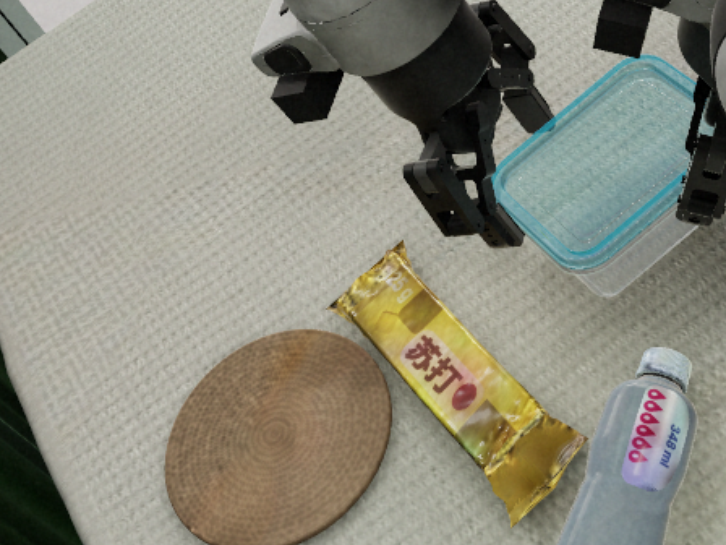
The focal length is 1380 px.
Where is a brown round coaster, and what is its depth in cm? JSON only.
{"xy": [229, 443], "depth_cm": 92.3}
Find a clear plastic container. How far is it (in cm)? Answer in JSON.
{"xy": [652, 240], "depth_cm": 85.2}
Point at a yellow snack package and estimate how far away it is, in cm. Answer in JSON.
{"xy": [514, 469], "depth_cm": 80.2}
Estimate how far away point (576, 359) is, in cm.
87.2
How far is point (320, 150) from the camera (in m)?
1.06
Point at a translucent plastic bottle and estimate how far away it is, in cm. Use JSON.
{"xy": [624, 506], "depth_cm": 74.5}
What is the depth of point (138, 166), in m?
1.13
